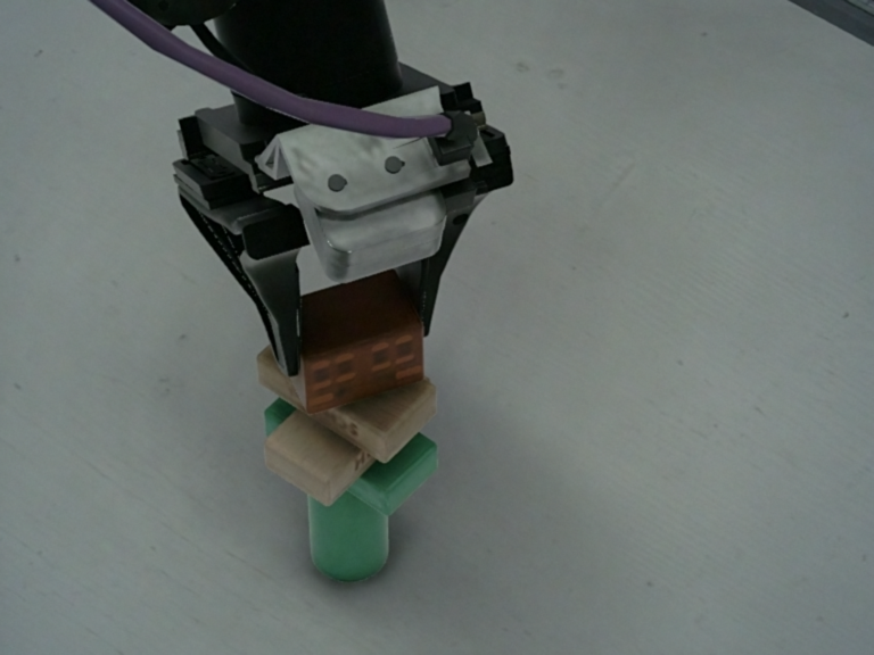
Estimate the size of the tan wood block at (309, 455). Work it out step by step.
Real size ≈ 3.4 cm
Endpoints: (273, 431), (352, 483)
Size in the image = sqrt((352 - 273)^2 + (483 - 431)^2) = 95 px
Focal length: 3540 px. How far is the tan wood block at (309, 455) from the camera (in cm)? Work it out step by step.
Distance from the camera = focal length * real size / size in the image = 3540 * 3.4 / 95 = 126.7 cm
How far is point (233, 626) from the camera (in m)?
1.352
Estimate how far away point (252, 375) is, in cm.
143.3
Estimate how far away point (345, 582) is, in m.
1.365
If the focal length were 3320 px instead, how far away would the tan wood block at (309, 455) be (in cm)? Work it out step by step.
Distance from the camera = focal length * real size / size in the image = 3320 * 3.4 / 95 = 118.8 cm
